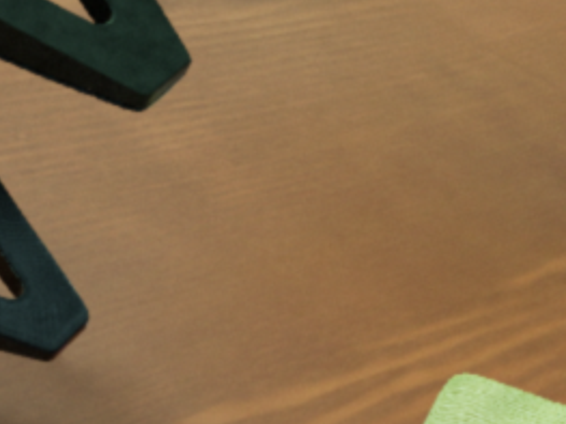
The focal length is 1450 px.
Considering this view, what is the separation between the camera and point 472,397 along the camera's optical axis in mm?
303

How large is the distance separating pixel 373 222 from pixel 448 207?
4.0 centimetres

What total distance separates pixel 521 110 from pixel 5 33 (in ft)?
1.37

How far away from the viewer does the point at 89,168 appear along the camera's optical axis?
496 mm

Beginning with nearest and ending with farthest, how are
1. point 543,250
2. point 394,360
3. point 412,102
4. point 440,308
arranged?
1. point 394,360
2. point 440,308
3. point 543,250
4. point 412,102

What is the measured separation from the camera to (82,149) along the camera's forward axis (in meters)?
0.50

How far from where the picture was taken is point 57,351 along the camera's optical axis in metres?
0.31

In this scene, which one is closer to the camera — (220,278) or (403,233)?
(220,278)

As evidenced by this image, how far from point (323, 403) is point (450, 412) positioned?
14.4cm

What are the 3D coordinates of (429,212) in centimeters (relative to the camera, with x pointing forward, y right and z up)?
(54.3, 5.5, 0.0)

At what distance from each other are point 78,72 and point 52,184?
0.773 ft

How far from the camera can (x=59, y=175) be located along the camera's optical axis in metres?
0.49

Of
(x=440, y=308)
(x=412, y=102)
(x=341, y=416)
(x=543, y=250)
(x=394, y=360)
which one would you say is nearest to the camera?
(x=341, y=416)

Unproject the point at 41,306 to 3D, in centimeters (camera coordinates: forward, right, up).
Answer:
(31.9, -5.3, -2.1)

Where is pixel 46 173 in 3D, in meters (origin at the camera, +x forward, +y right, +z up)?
(0.486, -0.079, 0.013)

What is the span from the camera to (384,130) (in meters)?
0.58

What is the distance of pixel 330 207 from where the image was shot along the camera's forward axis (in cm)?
52.4

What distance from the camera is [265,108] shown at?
56.7cm

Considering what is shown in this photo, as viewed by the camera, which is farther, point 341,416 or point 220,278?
point 220,278

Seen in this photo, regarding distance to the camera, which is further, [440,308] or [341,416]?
[440,308]

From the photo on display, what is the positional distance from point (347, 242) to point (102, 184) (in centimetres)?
8.8

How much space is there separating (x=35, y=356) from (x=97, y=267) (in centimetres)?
14.0

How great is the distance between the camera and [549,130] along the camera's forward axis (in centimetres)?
62.9
